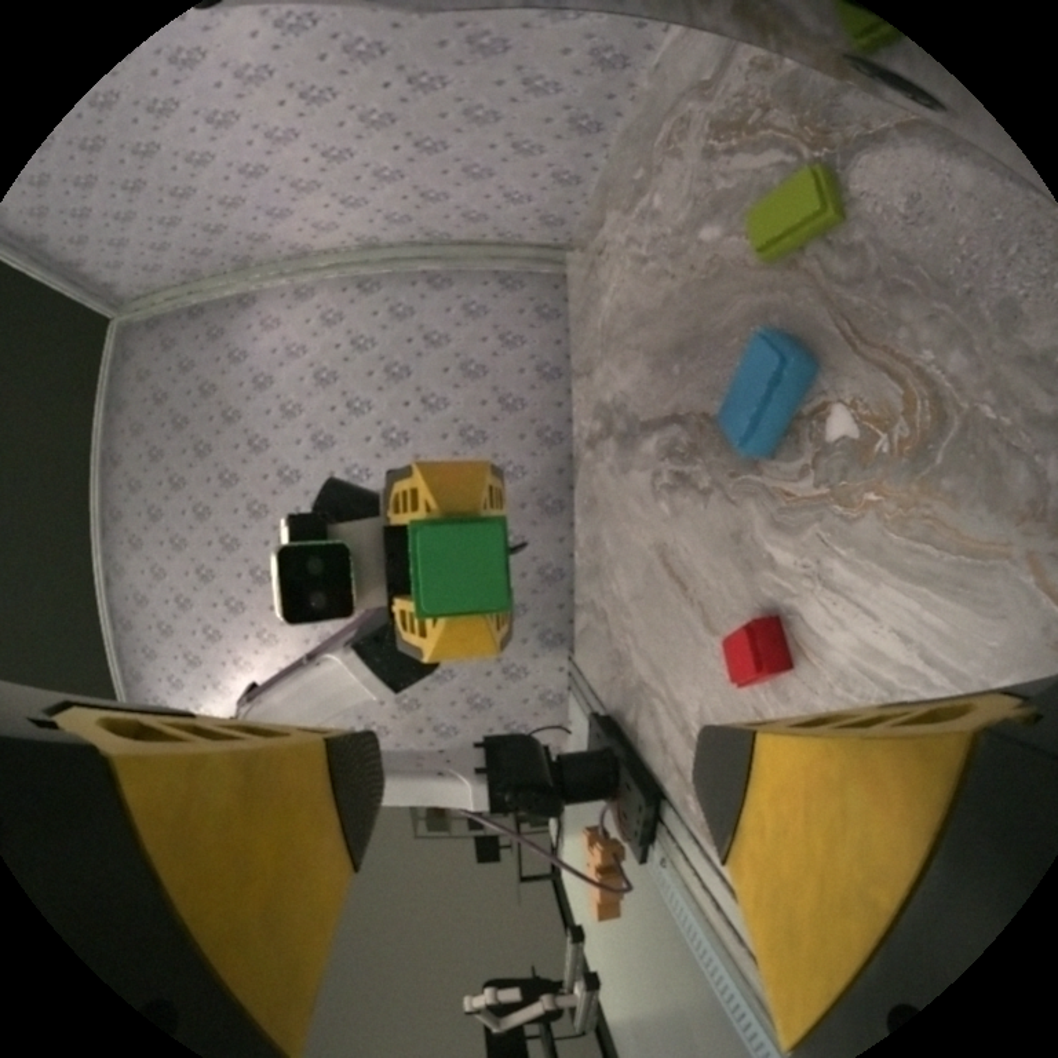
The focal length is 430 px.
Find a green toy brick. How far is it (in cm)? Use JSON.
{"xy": [480, 553], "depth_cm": 12.9}
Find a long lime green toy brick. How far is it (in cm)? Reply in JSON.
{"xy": [785, 226], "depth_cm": 14.5}
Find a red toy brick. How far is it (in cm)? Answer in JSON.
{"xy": [748, 666], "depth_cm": 19.3}
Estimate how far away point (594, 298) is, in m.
0.512
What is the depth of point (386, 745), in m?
0.698
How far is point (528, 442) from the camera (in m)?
0.707
